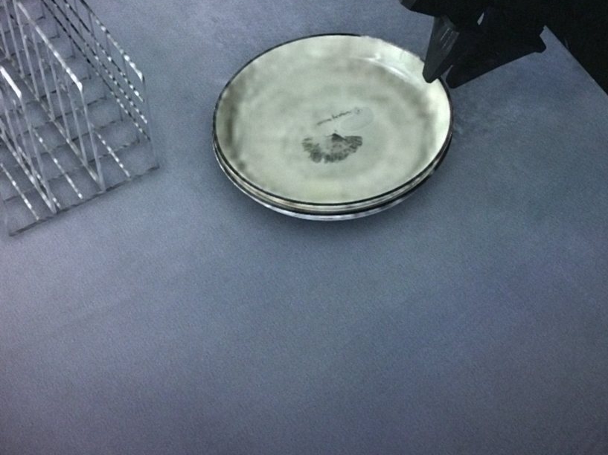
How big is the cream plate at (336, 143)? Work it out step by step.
Actual size ~ 17.9 cm
Opposite edges: (212, 122), (453, 122)
Size in the image = 453 - 212 = 241 px
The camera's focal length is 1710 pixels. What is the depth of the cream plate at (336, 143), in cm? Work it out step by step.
Distance from the camera = focal length * actual size / size in the image = 1710 * 17.9 / 241 = 127.0 cm
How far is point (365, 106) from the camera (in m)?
1.309
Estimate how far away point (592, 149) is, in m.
1.294
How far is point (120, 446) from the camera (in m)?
1.126
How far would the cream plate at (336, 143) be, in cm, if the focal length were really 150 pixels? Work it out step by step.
Distance from the camera = focal length * actual size / size in the image = 150 * 17.9 / 241 = 11.1 cm
